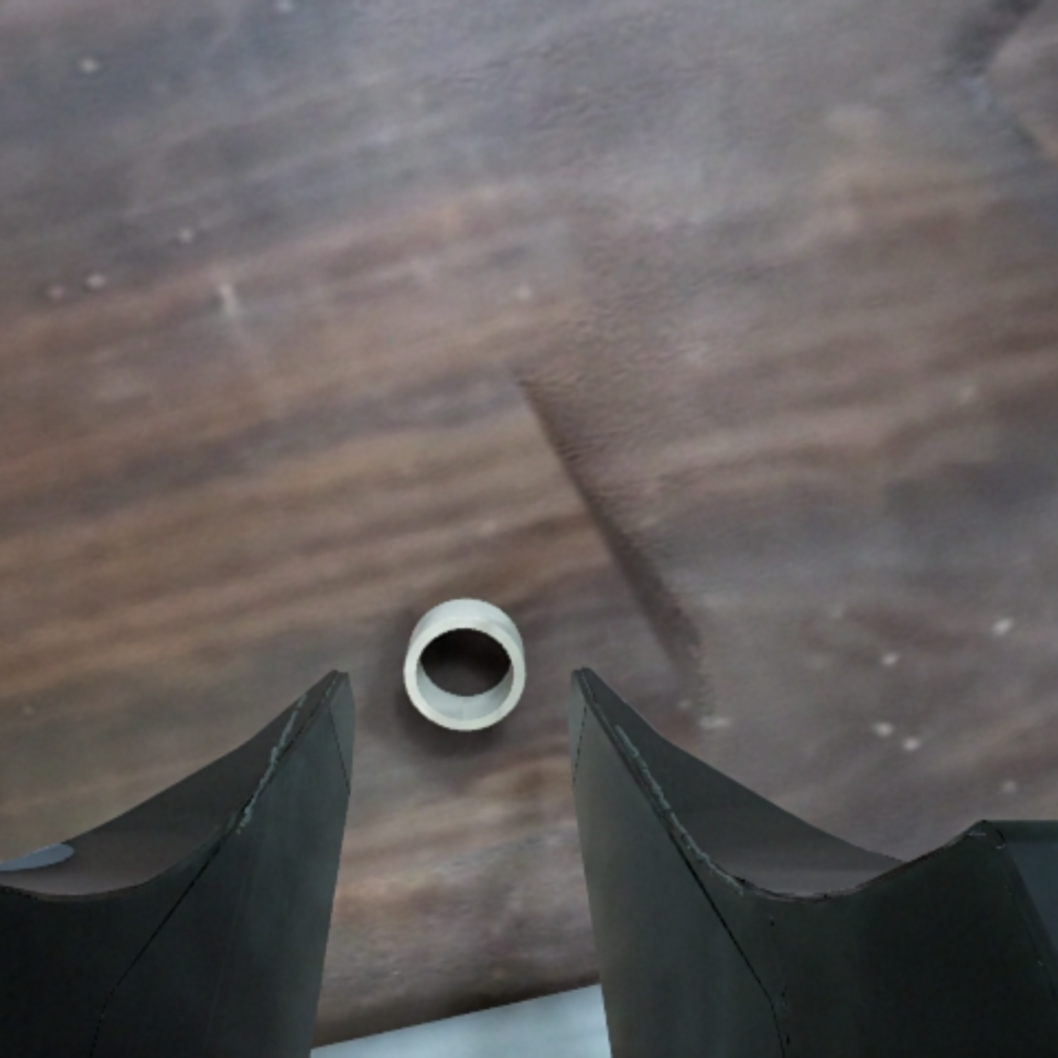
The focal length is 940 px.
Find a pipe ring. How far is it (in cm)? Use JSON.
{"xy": [461, 611], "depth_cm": 16.4}
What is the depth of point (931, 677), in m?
0.172
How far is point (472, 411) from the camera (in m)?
0.164
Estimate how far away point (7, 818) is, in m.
0.185
